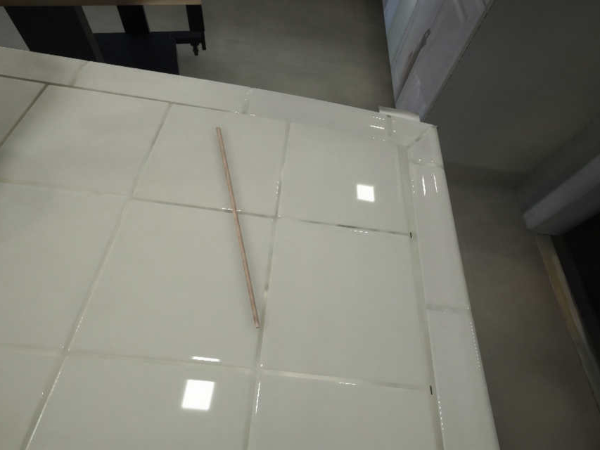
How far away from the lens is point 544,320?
4.160 feet

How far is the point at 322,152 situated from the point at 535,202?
153.8 centimetres

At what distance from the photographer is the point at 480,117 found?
50.17 inches

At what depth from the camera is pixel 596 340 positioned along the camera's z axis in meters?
1.256

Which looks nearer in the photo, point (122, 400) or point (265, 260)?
point (122, 400)

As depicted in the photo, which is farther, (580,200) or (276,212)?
(580,200)

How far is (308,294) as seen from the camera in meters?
0.229

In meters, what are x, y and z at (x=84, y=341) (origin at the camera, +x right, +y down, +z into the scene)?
(-0.128, 0.069, 0.195)

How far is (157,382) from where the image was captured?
0.190 meters

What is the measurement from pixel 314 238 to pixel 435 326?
0.104m

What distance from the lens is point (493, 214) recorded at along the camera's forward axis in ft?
4.962

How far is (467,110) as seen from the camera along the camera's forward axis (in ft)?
4.098

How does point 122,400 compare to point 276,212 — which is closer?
point 122,400

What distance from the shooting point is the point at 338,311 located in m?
0.226

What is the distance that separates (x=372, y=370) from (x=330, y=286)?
5.9 centimetres

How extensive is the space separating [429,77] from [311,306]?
1308mm

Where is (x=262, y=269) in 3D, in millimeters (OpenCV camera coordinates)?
(-26, 32, 235)

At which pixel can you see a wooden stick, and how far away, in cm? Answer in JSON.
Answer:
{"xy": [249, 280], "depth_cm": 22.5}
